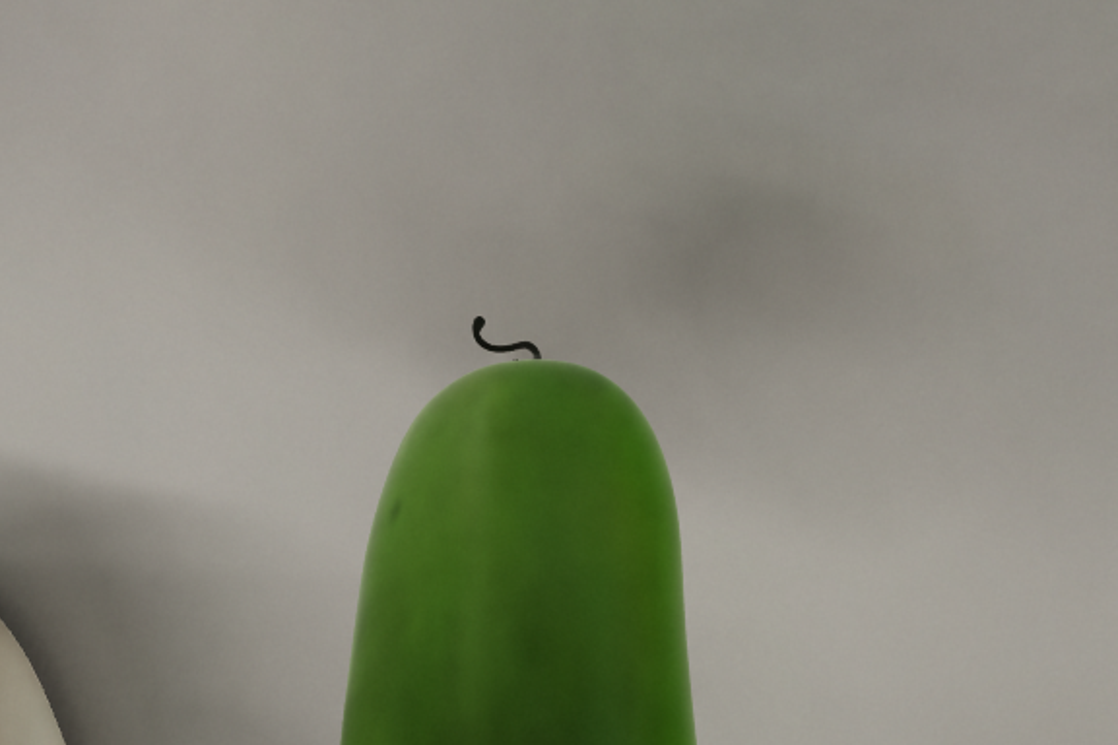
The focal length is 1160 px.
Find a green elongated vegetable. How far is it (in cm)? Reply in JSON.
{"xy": [556, 501], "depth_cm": 16.0}
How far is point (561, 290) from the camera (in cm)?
33.5
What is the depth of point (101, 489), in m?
0.325
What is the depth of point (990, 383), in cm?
37.0
